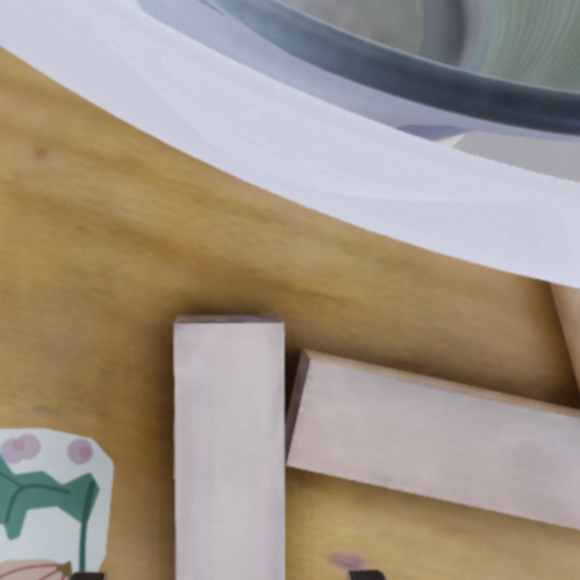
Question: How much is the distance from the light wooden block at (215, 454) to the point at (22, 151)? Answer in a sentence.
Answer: I'd say 8.3cm.

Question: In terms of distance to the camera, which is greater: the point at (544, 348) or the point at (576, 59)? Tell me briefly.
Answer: The point at (544, 348), by depth.

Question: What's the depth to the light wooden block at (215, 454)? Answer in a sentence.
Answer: I'd say 15.1cm.

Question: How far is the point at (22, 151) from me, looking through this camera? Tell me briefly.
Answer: Approximately 15.7cm.

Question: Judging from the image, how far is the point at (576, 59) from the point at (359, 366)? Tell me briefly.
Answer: approx 7.7cm

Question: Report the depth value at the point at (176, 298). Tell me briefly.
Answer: Looks like 16.3cm.

